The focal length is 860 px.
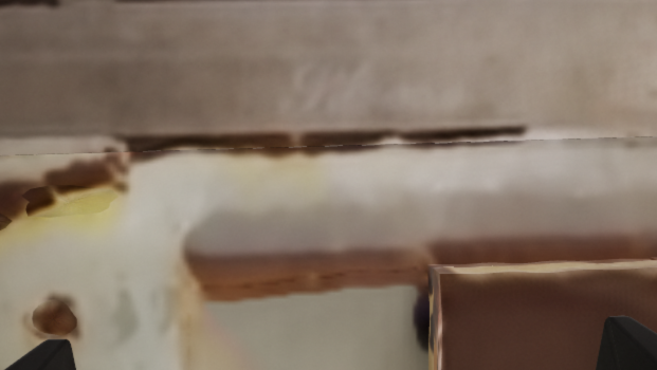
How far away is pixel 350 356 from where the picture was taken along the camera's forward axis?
0.201 m

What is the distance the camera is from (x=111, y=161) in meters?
0.202

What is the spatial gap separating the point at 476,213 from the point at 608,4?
5.8 cm

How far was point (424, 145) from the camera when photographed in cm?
20.2

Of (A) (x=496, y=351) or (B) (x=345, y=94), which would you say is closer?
(A) (x=496, y=351)

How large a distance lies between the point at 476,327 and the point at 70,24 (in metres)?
0.115

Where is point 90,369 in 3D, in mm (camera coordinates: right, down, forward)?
(-55, 43, 202)

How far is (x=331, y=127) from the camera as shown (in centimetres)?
20.0

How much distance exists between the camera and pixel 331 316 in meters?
0.201

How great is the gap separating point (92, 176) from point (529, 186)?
0.335 feet

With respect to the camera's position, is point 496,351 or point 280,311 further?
point 280,311

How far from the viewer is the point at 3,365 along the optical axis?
0.202 m

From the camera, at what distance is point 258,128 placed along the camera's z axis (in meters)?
0.200

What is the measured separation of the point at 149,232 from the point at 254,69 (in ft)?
0.148

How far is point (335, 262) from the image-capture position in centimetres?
20.2

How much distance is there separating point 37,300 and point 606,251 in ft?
0.437

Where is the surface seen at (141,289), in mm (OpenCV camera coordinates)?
(-43, 24, 202)

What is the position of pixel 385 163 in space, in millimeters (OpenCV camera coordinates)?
(13, -5, 202)

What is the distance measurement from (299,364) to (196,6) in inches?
3.41

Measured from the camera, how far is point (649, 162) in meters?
0.201
